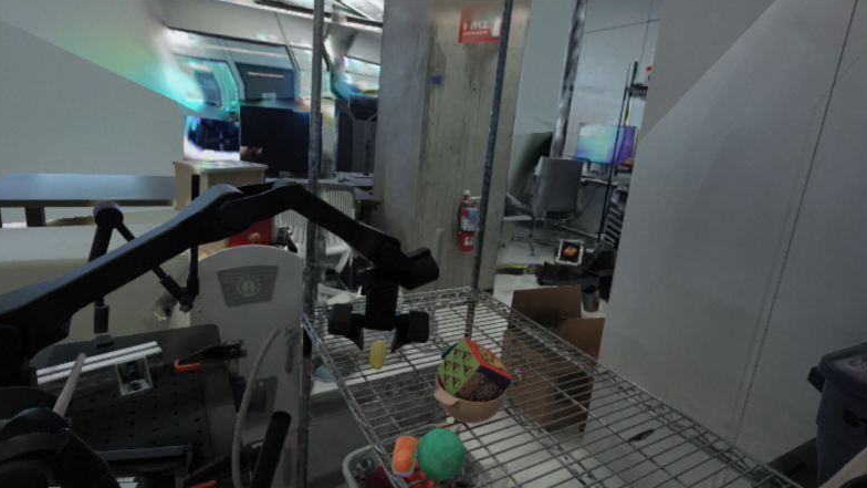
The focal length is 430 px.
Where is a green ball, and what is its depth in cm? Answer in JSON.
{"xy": [442, 452], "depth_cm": 57.4}
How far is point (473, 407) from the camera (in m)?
0.680
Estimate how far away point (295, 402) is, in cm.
117.1
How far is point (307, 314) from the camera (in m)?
1.064
